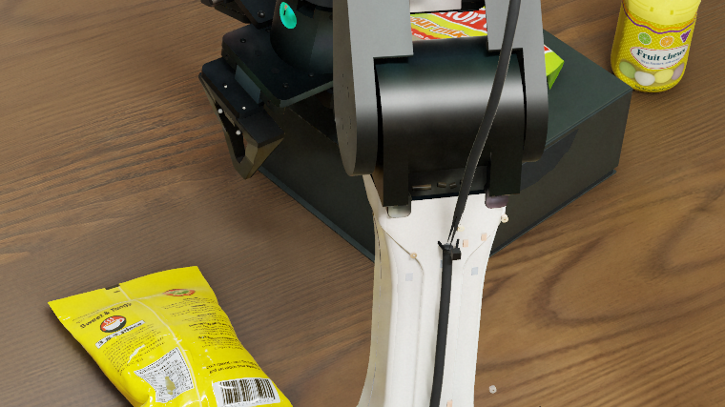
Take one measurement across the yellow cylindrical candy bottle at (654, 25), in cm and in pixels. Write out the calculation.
Physical span ≈ 5.7 cm
Edge pixels: (618, 17), (692, 34)
Apparent span = √((692 - 618)² + (34 - 17)²) = 76 px
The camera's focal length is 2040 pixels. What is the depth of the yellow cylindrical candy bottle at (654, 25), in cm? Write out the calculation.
Depth = focal length · physical span / apparent span = 2040 · 5.7 / 76 = 153.0 cm
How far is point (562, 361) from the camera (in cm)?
136.7
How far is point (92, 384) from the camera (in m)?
1.347
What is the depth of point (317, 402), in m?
1.338
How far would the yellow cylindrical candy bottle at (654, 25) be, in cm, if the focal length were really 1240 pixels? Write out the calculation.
Depth = focal length · physical span / apparent span = 1240 · 5.7 / 76 = 93.0 cm
